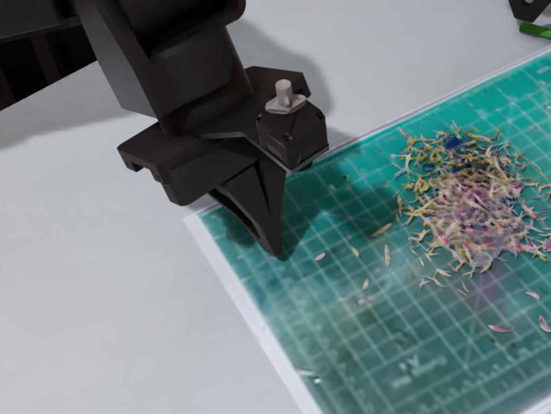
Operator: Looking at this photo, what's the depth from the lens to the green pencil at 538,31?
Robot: 65.2 cm
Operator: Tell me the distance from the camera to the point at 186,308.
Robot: 53.3 cm
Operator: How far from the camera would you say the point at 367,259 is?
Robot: 54.2 cm
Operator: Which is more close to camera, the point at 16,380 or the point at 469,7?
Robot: the point at 16,380
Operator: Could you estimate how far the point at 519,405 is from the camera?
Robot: 47.6 cm
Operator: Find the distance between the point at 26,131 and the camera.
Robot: 63.7 cm
